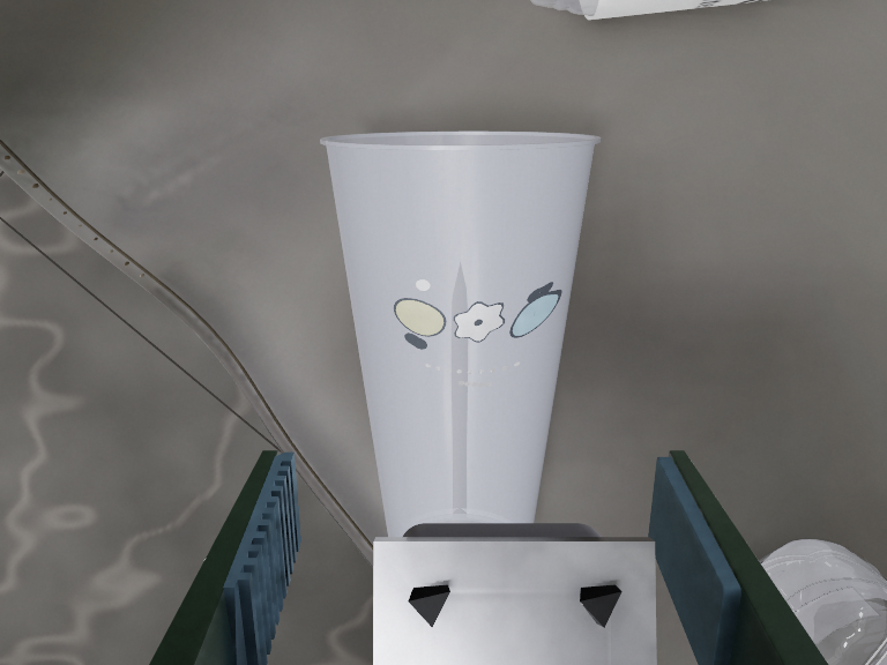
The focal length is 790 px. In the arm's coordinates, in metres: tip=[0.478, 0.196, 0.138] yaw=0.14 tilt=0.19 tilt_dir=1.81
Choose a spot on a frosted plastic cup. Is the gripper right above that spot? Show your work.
Frosted plastic cup: at (485, 217)
Spot straight below the gripper: (469, 429)
Offset right in the picture ~ 0.003 m
Offset up in the picture ~ 0.063 m
Picture right, in the arm's axes = (cos(yaw), sin(yaw)) = (cos(0.14), sin(0.14)) = (0.990, 0.140)
Picture up, in the arm's axes = (-sin(yaw), cos(yaw)) = (-0.140, 0.990)
Move = offset right * picture right + offset up * picture up = 0.003 * (0.990, 0.140) + 0.063 * (-0.140, 0.990) = (-0.006, 0.063) m
Target = tip + move = (0.478, 0.196) + (-0.006, 0.063) = (0.472, 0.259) m
Distance to move = sqrt((-0.006)**2 + 0.063**2) = 0.063 m
Lined up (within 0.02 m)? 0.063 >= 0.02, so no
